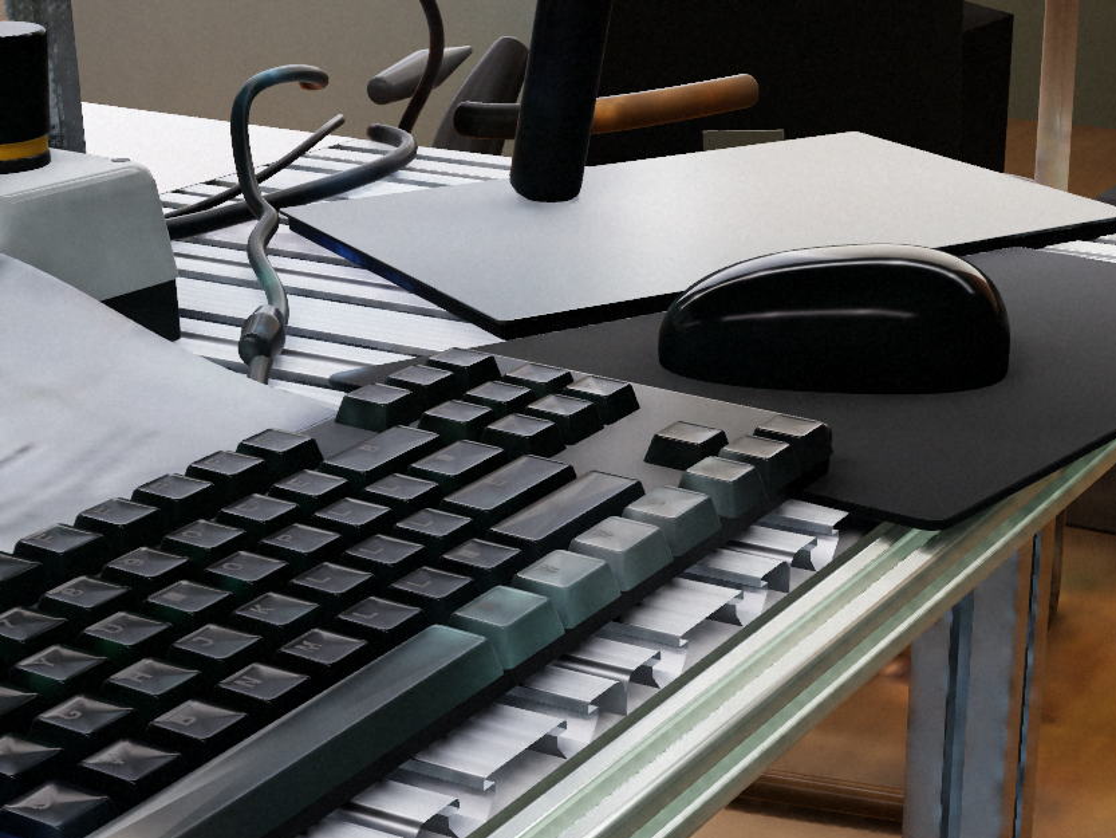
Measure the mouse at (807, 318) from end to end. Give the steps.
True size ≈ 10.2 cm
Endpoints: (663, 318), (1008, 318)
Size in pixels = 1008 − 663 = 345 px
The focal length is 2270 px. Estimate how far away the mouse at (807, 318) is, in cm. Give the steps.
Depth = focal length × true size / size in pixels = 2270 × 10.2 / 345 = 67.1 cm
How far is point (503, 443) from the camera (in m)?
0.561
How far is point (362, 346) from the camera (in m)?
0.732
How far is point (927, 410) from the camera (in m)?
0.649
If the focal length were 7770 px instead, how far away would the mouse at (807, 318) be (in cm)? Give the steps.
Depth = focal length × true size / size in pixels = 7770 × 10.2 / 345 = 229.7 cm
